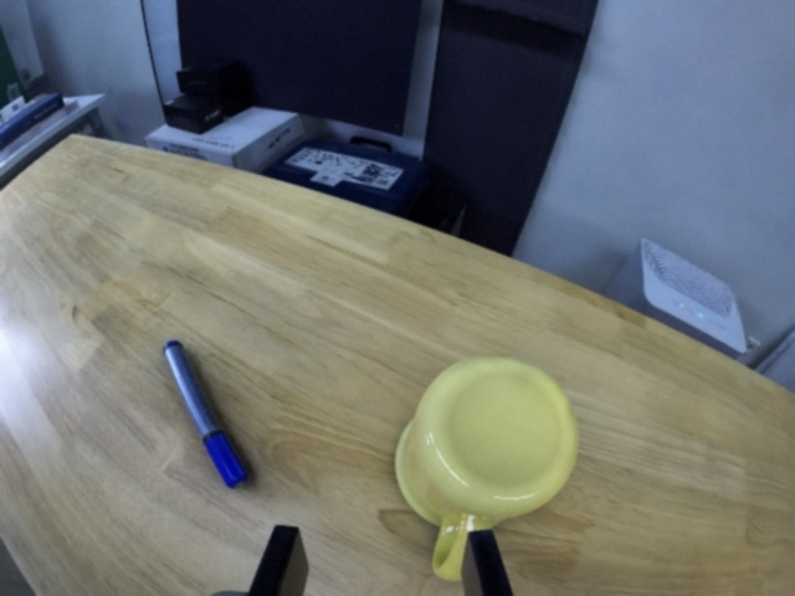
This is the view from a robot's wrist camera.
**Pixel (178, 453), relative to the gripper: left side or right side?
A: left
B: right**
A

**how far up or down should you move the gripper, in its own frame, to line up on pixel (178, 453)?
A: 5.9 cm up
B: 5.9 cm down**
B

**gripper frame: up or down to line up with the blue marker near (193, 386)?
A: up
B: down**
B

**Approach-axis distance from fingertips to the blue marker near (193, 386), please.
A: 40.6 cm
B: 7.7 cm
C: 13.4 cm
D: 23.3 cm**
C

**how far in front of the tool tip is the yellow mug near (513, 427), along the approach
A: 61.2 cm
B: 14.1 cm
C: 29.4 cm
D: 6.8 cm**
D

